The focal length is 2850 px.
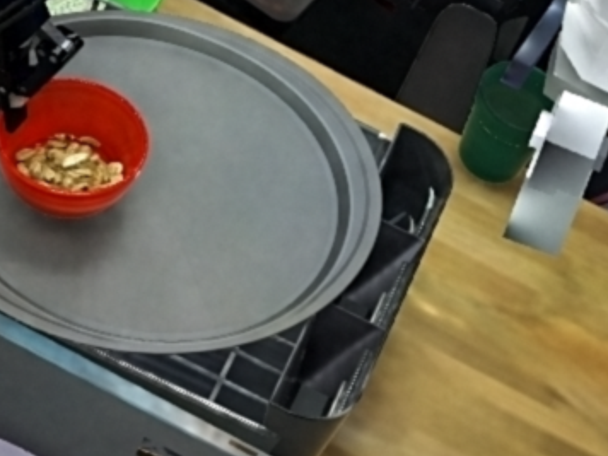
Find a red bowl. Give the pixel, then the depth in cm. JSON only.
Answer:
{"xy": [113, 115], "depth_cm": 203.5}

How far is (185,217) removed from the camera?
2.070 metres

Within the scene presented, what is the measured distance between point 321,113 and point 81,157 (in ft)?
0.739

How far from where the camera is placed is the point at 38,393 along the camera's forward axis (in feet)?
6.589

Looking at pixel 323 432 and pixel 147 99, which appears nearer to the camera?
pixel 323 432

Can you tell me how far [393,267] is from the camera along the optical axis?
7.016 ft

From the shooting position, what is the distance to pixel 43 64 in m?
1.939

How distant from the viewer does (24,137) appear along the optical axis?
2033 mm

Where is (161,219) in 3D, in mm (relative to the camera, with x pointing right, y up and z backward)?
(-103, 6, -2063)

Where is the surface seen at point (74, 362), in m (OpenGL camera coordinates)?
(-0.160, -0.094, -1.984)

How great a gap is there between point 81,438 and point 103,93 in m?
0.246

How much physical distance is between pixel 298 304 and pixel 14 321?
20.2 centimetres

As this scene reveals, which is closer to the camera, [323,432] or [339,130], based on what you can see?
[323,432]

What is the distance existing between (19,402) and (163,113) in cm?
25.6

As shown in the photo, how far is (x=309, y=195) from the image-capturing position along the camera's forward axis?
2.111 meters

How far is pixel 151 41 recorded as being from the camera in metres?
2.179

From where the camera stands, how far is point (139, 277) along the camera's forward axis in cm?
202.2
